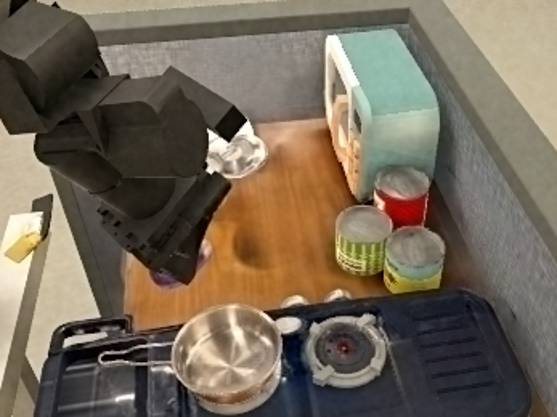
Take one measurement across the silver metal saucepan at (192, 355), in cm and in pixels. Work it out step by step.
True size ≈ 7.4 cm
Endpoints: (181, 328), (212, 402)
Size in pixels = sqrt((212 - 181)^2 + (402 - 328)^2) = 80 px
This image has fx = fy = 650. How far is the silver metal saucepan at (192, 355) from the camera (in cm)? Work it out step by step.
Distance = focal length * true size / size in pixels = 650 * 7.4 / 80 = 60.1 cm
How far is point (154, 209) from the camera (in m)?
0.54
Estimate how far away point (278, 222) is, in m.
0.81
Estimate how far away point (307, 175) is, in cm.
87.7
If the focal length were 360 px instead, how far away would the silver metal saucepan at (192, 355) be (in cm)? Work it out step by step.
Distance = focal length * true size / size in pixels = 360 * 7.4 / 80 = 33.3 cm
